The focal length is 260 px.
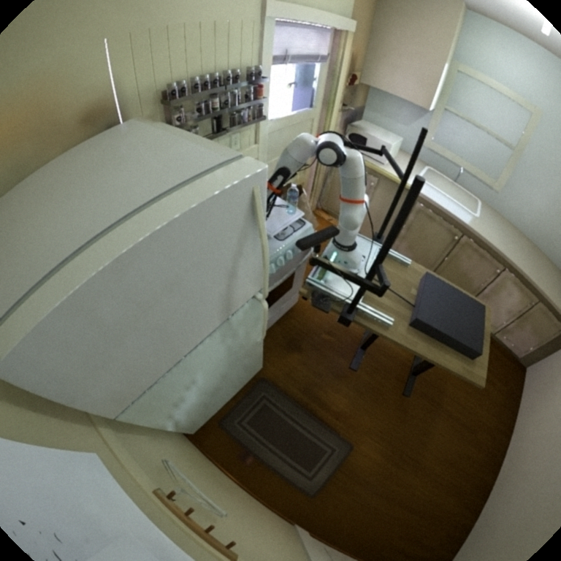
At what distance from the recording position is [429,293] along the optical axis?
126.7 cm

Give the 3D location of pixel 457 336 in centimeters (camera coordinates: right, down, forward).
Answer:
(93.9, 29.6, 111.9)

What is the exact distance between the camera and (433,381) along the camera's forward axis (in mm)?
1873

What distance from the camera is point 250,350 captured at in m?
1.309

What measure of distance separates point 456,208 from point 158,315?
235.3 cm

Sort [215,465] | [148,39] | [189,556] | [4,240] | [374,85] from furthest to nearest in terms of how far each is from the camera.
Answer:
1. [374,85]
2. [215,465]
3. [148,39]
4. [4,240]
5. [189,556]

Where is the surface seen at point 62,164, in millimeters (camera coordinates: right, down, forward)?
(-723, -384, 574)

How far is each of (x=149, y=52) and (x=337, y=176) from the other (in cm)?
209.3

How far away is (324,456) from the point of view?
152.3cm

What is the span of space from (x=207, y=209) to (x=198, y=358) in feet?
1.899

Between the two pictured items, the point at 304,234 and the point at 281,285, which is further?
the point at 281,285

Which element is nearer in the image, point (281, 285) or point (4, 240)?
point (4, 240)

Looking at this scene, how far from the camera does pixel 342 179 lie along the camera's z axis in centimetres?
101.7

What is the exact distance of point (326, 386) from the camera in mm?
1847

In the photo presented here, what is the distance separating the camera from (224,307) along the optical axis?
31.25 inches

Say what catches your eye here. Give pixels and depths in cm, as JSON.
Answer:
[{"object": "freezer door", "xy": [183, 285], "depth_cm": 56.6}]

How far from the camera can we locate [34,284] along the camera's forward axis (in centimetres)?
32.0

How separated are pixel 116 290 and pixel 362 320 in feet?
3.681
